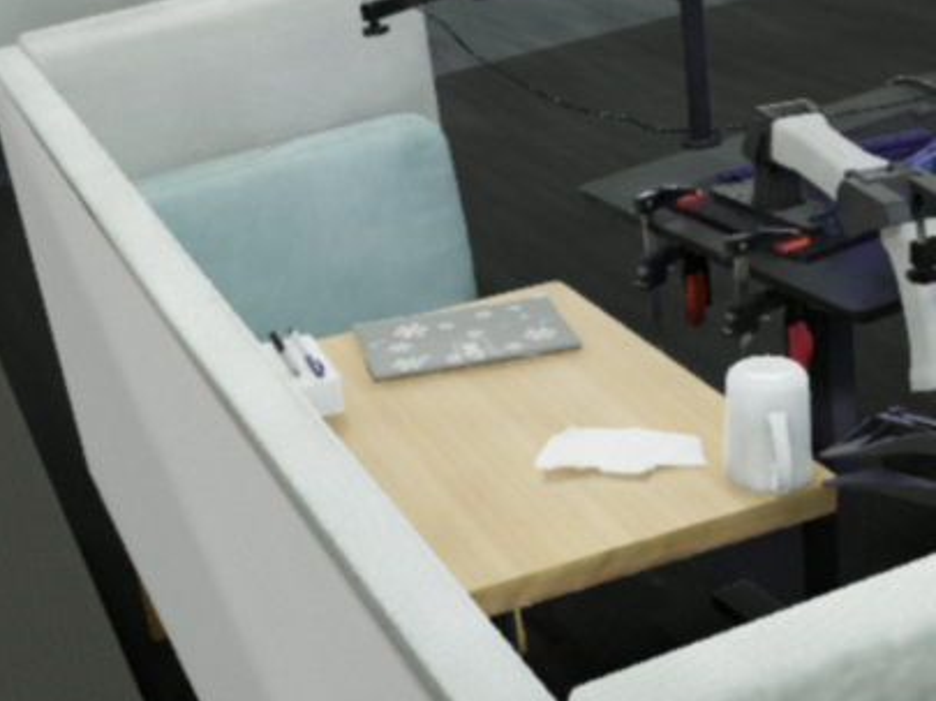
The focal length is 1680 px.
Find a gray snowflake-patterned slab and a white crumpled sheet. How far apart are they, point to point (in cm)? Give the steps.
Gray snowflake-patterned slab: at (535, 334), depth ≈ 213.3 cm
White crumpled sheet: at (629, 449), depth ≈ 183.1 cm
Gap across the image ≈ 14.0 cm
Depth gap = 213.3 − 183.1 = 30.2 cm
Total distance = √(gap across the image² + depth gap²) = √(14.0² + 30.2²) = 33.3 cm
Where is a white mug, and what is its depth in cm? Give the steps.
Position in the image: (768, 401)
Opposite edges: (768, 356), (768, 495)
Size in the image = 495 − 356 = 139 px
Real size ≈ 14.2 cm
Distance from the camera = focal length × real size / size in the image = 1680 × 14.2 / 139 = 171.6 cm
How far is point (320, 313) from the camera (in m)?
2.717
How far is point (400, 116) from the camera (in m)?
2.726
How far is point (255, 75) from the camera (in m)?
2.681
